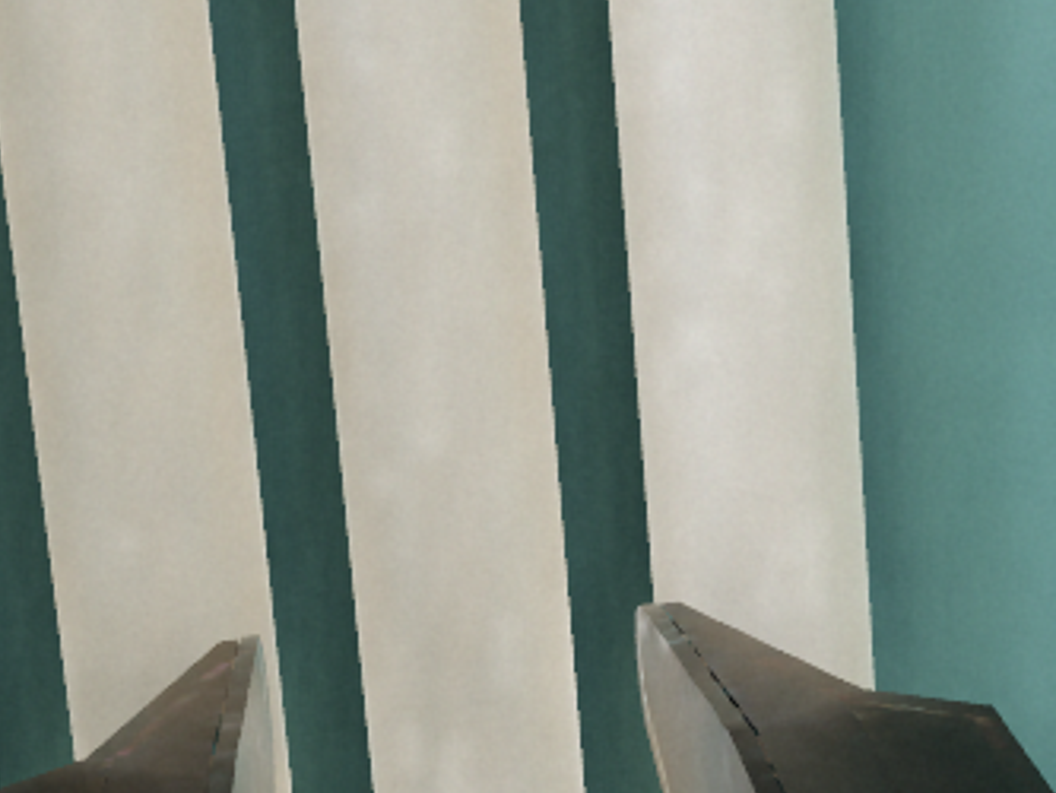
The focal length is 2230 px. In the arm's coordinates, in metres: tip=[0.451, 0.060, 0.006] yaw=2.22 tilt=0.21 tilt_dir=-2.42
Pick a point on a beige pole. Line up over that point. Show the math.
Beige pole: at (724, 214)
Spot straight below the gripper: (443, 612)
Offset right in the picture ≈ 0.021 m
Offset up in the picture ≈ 0.026 m
Picture right, in the arm's axes = (cos(yaw), sin(yaw)) = (cos(2.22), sin(2.22)) = (-0.605, 0.797)
Picture up, in the arm's axes = (-sin(yaw), cos(yaw)) = (-0.797, -0.605)
Move = offset right · picture right + offset up · picture up = 0.021 · (-0.605, 0.797) + 0.026 · (-0.797, -0.605) = (-0.033, 0.001) m
Target = tip + move = (0.451, 0.060) + (-0.033, 0.001) = (0.418, 0.061) m
Length of the move = √((-0.033)² + 0.001²) = 0.033 m
Lined up before the move (within 0.02 m)? 0.033 ≥ 0.02, so no
